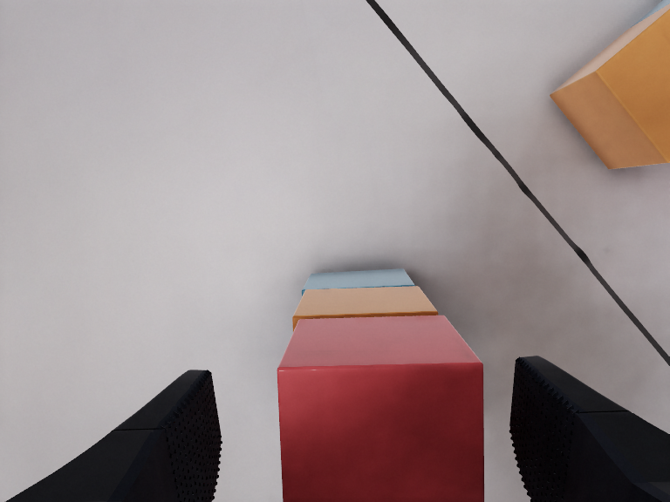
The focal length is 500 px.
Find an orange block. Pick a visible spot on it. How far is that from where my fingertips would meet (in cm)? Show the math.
Where the fingertips would meet: at (364, 389), depth ≈ 12.1 cm
Orange block: at (397, 302), depth ≈ 14.7 cm
Ahead = object depth - fingertip depth = 14.7 - 12.1 = 2.6 cm
Right of the fingertips ≈ 1.1 cm
Down from the fingertips ≈ -1.8 cm
Straight-line distance = √(ahead² + right² + down²) = √(2.6² + 1.1² + (-1.8)²) = 3.3 cm
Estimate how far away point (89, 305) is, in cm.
22.1
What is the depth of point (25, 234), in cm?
21.8
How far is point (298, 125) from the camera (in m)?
0.209
